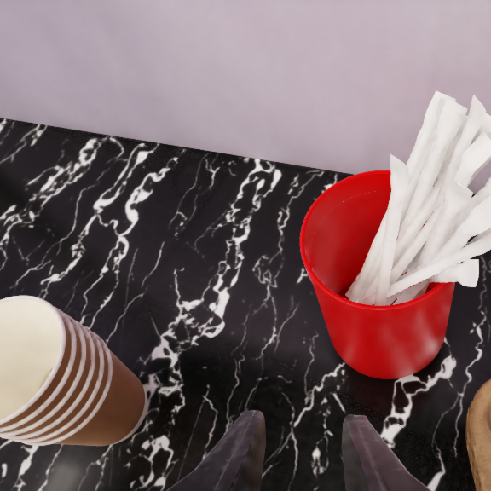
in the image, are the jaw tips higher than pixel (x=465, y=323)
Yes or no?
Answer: No
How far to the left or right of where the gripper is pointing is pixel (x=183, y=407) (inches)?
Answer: Left by 4.5 in
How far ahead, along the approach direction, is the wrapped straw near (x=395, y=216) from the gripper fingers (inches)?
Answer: 6.3 in
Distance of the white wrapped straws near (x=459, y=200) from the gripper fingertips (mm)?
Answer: 160 mm
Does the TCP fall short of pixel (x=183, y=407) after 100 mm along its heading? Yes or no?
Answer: Yes
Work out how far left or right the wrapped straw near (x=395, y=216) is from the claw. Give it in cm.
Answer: Right by 4.9 cm
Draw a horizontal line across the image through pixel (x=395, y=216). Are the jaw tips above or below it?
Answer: Below
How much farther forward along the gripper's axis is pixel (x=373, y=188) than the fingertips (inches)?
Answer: 9.2 in
